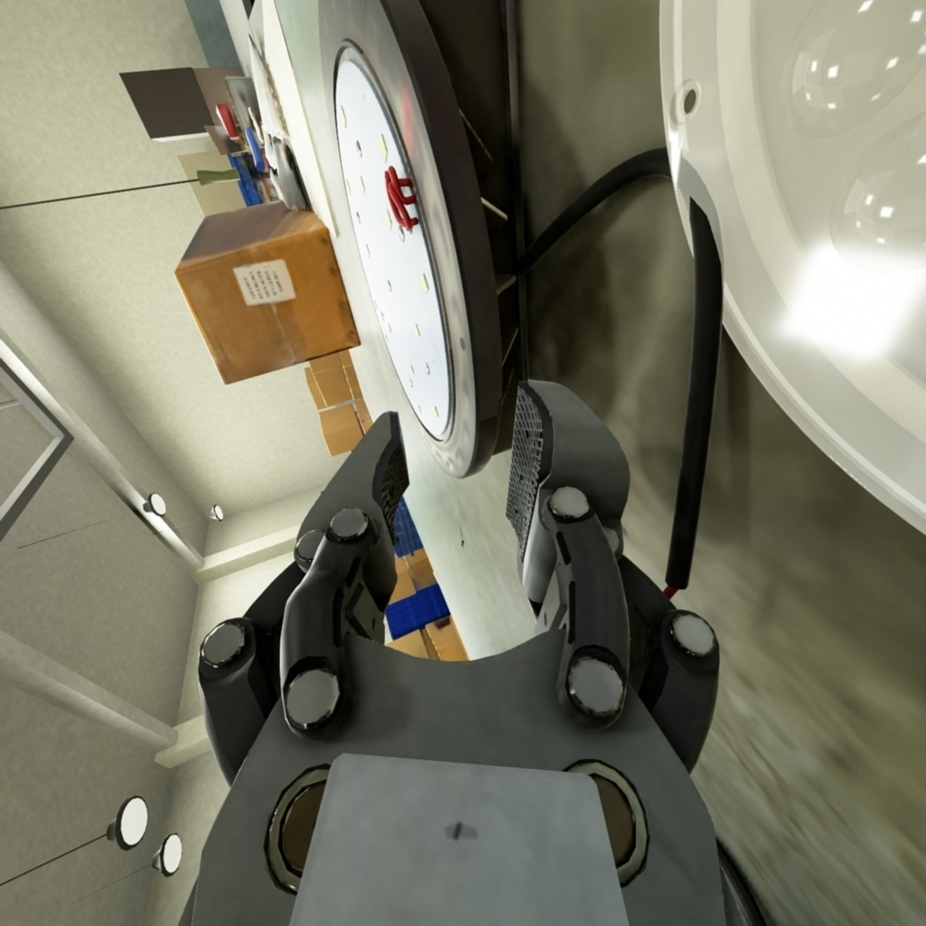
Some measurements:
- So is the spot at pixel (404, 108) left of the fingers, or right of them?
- Left
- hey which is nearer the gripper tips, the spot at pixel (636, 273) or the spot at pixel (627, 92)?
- The spot at pixel (636, 273)
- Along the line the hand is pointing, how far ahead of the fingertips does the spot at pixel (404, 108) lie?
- 0.044 m
